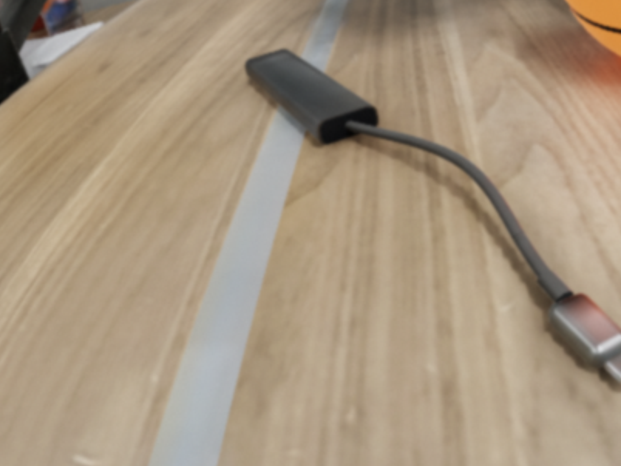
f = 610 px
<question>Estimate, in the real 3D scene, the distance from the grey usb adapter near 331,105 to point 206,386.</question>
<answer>14.3 cm</answer>
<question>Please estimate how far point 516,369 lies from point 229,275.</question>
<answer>9.4 cm</answer>
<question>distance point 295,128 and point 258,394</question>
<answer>15.1 cm</answer>
